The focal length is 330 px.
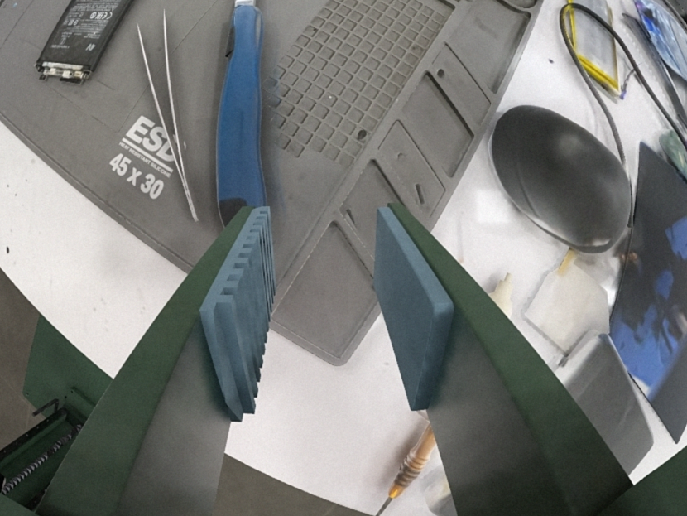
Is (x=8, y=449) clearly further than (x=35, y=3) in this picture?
Yes

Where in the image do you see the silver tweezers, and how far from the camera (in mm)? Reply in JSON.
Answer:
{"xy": [173, 99], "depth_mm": 143}

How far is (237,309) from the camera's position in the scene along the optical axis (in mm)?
47

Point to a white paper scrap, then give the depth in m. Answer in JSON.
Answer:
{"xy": [560, 292], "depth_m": 0.171}

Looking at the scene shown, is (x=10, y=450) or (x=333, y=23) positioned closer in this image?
(x=333, y=23)

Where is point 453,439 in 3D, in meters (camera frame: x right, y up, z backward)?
(0.016, -0.026, -0.041)

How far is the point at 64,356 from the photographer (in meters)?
0.609

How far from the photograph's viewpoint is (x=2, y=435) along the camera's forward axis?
835mm

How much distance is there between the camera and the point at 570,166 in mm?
138

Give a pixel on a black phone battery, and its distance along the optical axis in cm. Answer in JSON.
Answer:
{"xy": [79, 25], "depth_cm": 13.2}

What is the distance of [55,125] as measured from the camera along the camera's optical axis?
142mm

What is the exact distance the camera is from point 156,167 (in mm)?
152

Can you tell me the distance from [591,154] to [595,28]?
140 mm

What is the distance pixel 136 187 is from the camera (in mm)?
151

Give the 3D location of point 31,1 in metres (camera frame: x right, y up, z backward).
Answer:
(-0.258, 0.214, -0.127)

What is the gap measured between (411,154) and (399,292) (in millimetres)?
115

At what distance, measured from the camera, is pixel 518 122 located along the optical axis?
0.489ft

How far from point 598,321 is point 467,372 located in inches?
8.24

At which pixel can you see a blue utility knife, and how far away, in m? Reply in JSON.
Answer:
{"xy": [242, 65], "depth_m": 0.139}

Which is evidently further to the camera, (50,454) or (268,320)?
(50,454)

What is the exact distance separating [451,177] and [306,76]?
0.300ft
